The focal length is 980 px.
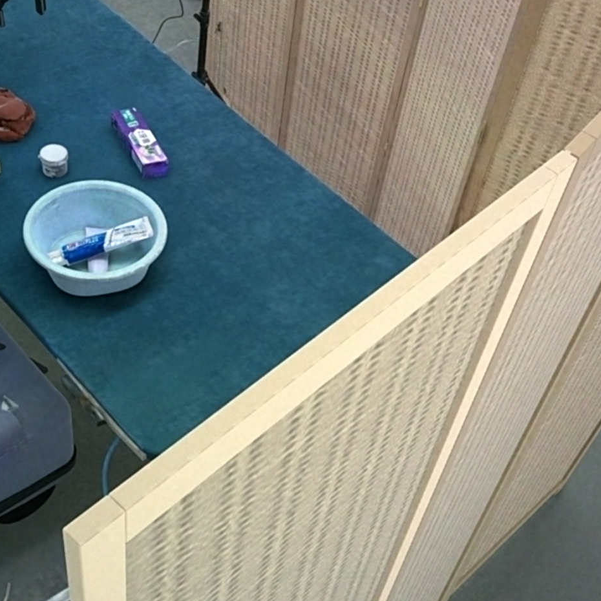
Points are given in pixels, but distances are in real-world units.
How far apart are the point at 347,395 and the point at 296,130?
2.489m

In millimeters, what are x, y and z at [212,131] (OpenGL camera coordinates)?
(-196, 375, -2185)

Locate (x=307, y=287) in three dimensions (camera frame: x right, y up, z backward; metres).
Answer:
(0.014, 0.026, -1.906)

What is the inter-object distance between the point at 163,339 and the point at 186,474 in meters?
1.226

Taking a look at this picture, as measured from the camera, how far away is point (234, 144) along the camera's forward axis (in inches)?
85.22

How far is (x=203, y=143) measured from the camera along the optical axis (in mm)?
2153

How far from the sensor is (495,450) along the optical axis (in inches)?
60.31

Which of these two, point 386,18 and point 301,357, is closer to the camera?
point 301,357

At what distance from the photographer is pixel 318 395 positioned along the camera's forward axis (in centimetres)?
67.7

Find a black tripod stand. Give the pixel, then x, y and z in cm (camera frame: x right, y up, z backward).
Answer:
(205, 21), at (-29.2, 85.5, -302.1)

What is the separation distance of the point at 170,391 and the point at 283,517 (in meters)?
0.940

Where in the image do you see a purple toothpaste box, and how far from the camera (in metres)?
[128,136], 2.075 metres

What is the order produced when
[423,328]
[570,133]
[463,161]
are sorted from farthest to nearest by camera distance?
[463,161]
[570,133]
[423,328]

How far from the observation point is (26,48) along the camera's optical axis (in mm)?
2300

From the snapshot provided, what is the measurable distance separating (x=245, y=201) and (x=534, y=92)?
61.9 centimetres

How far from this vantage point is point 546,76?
1.891m

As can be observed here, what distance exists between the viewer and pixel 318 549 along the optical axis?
939 mm

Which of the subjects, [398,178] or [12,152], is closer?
[12,152]

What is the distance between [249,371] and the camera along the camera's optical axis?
1.752 m
